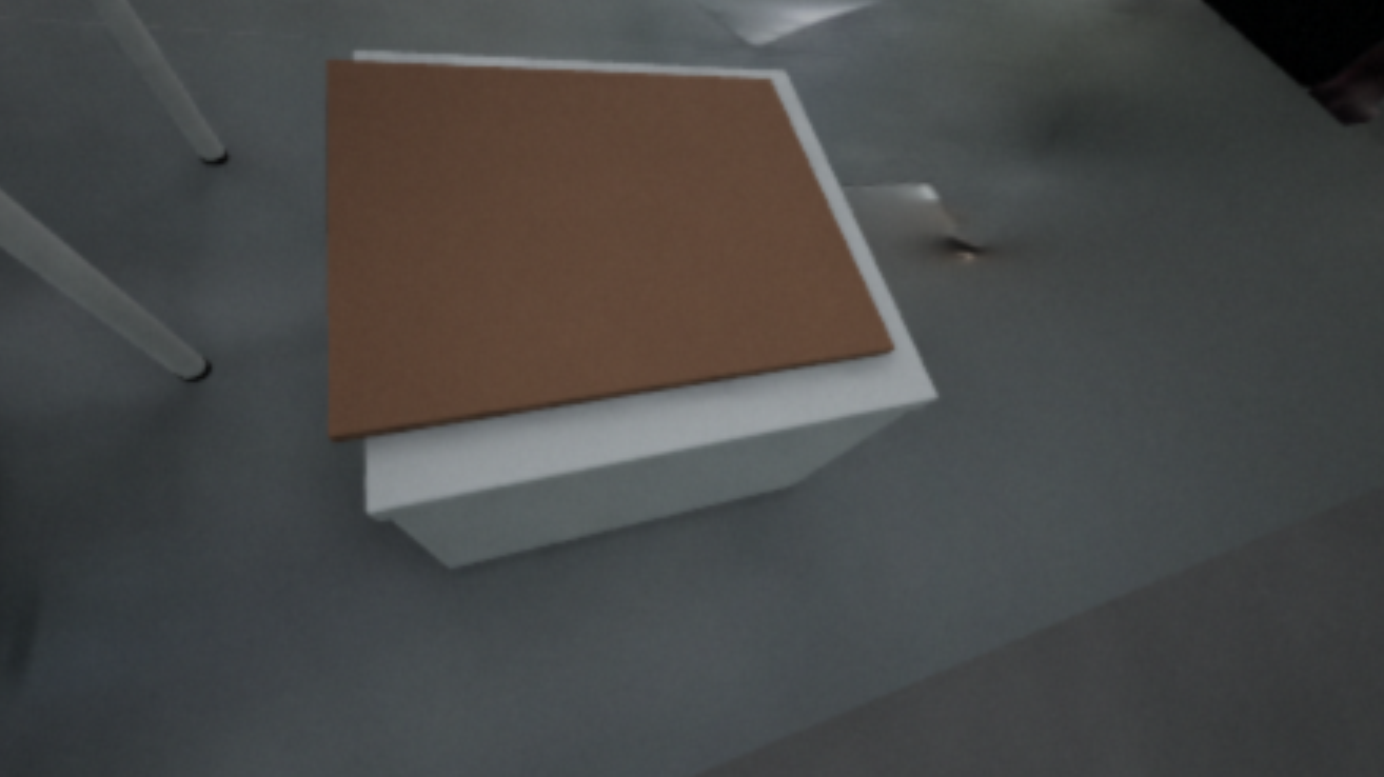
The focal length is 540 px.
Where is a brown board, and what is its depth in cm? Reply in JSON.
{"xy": [497, 247], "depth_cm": 59.0}
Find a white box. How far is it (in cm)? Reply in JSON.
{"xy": [725, 424], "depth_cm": 58.5}
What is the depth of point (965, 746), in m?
0.925
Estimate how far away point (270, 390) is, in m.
0.899
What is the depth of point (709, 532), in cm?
97.9
